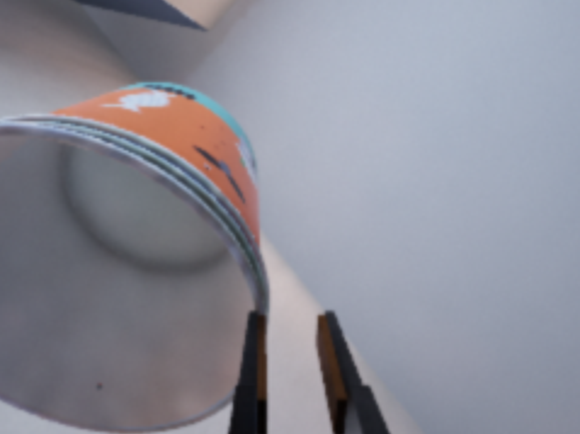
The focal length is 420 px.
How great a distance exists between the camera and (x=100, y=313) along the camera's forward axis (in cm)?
26.3

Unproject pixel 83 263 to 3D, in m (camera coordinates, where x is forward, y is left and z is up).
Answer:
(0.279, 0.147, -0.033)

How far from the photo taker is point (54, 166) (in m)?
0.261

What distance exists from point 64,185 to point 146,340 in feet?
0.400

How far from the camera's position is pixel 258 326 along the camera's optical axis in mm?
155

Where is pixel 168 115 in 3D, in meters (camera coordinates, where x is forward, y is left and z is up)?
(0.201, 0.062, 0.050)

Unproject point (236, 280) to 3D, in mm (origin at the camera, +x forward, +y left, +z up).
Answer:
(264, 37, -41)

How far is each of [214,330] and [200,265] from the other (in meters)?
0.077

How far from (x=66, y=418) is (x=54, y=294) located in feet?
0.253

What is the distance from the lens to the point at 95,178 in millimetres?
275

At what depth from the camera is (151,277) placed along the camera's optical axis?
0.992ft

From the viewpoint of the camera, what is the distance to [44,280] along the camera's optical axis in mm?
248

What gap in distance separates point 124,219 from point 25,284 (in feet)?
0.254

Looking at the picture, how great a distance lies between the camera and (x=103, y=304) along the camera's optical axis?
0.269 metres

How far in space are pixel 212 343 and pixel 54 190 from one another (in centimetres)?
14.8

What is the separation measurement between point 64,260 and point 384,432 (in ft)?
0.789

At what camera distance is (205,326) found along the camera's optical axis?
254mm

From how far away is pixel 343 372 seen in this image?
0.133 metres
